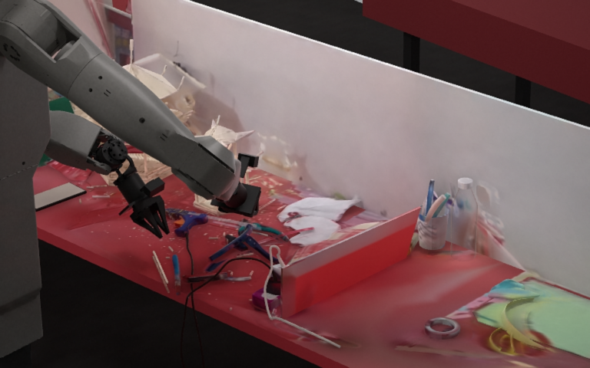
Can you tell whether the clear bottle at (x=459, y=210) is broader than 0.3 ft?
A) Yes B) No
B
